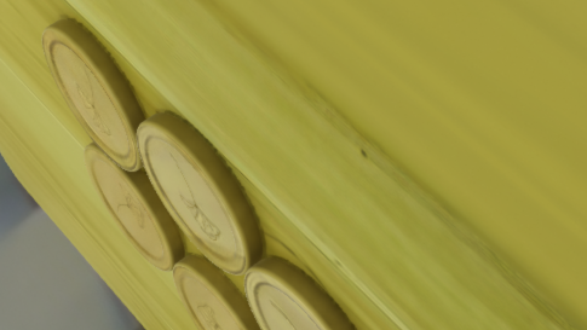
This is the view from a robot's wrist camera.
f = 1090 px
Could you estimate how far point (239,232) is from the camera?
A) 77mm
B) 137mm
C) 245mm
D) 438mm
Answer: D
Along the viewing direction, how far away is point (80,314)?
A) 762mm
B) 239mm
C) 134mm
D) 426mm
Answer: A
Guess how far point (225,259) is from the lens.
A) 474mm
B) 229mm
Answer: A
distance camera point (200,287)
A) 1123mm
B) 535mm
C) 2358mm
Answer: B
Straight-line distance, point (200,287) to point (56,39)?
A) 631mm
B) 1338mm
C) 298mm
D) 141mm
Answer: D
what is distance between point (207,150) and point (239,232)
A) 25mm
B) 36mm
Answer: B
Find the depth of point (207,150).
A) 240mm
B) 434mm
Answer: B
